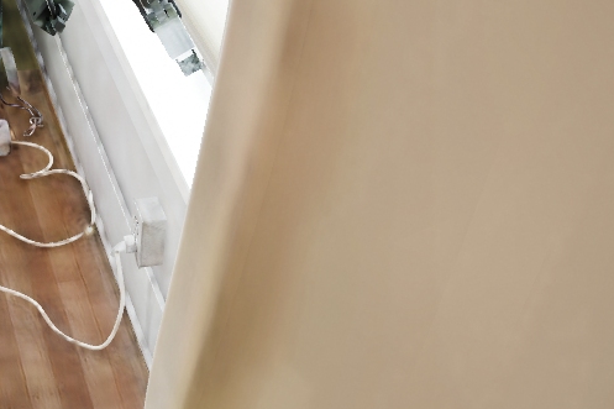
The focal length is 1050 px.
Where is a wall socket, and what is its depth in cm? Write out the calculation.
Pixel: (152, 250)
Endpoints: (148, 197), (148, 266)
Span in pixels = 266 - 197 = 69 px
Physical span: about 12.1 cm
Depth = focal length * physical span / span in pixels = 1050 * 12.1 / 69 = 184.1 cm
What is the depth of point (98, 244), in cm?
221.0
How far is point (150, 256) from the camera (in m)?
1.815
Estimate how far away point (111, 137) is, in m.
2.109
